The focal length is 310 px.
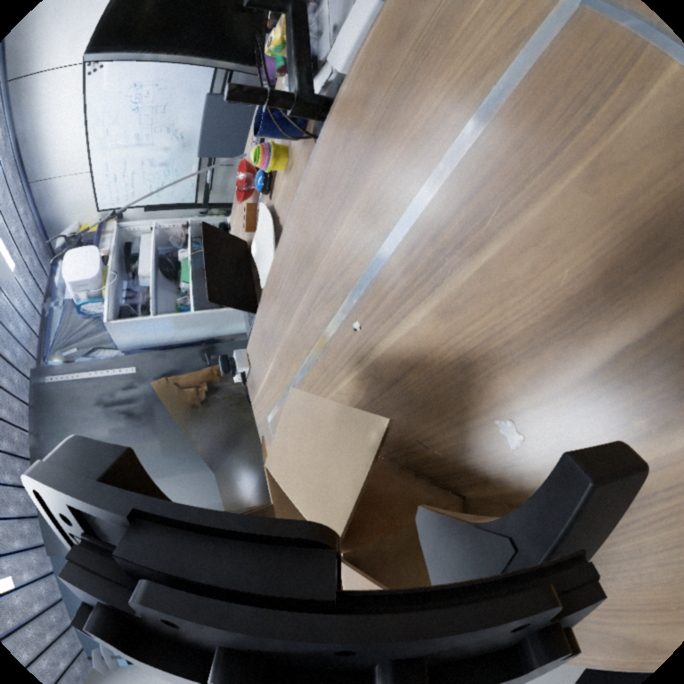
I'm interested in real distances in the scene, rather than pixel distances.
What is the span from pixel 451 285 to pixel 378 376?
153 mm

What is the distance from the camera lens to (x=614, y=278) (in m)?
0.131

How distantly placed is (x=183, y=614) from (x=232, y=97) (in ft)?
1.765

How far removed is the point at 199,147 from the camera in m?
1.417

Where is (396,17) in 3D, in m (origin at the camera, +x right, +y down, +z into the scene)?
(0.064, -0.378, 0.219)

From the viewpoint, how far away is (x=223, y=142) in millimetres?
1455

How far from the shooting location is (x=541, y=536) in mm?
48

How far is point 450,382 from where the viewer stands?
0.870 feet

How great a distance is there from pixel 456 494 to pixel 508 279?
0.201m

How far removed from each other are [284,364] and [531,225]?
579 mm

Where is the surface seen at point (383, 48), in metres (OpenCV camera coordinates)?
(0.049, -0.348, 0.254)

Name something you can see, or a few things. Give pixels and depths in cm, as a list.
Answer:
- black laptop (232, 277): 97.1 cm
- white plate (267, 248): 86.0 cm

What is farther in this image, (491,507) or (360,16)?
(360,16)

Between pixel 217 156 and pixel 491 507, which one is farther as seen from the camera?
pixel 217 156

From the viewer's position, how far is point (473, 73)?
0.576ft

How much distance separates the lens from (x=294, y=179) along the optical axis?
65.2cm

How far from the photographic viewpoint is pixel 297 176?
63.7 cm

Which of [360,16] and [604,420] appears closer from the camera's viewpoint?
[604,420]
